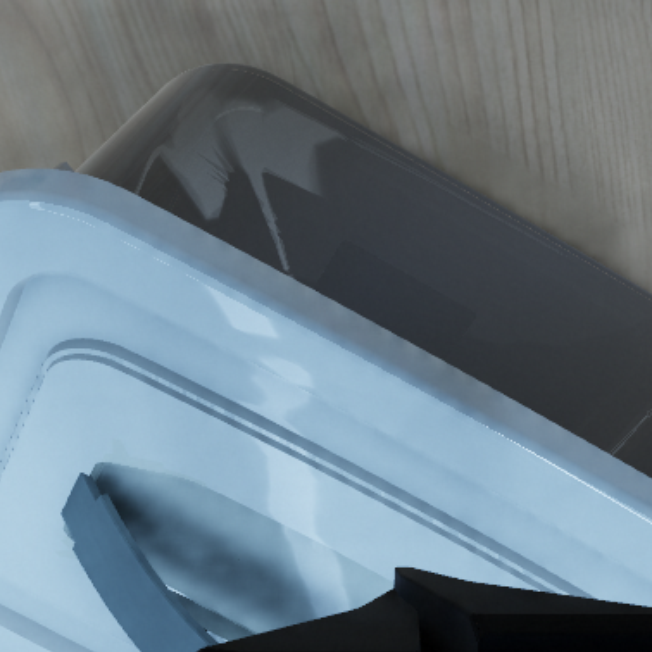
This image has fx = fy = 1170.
In gripper-forward terms, how far away is point (545,57) from the tips in inches? Number only.

8.2

Would you say point (545,57) is left or right of the gripper?

right

how far left-right is point (282,502) relative to the hand
I need it in inches.

0.9 to the left

What's the spacing between the jaw tips and point (187,489) in inches? Number only.

5.6

vertical offset, wrist-cam image, gripper line to point (545,57)
I need it in inches.

3.1 up

